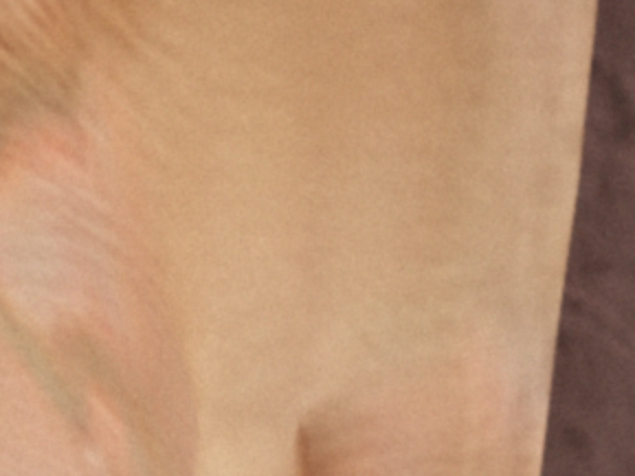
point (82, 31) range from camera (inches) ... 5
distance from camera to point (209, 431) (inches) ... 5
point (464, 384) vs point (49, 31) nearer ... point (464, 384)
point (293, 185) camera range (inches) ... 5
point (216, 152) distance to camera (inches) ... 5
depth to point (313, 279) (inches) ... 5
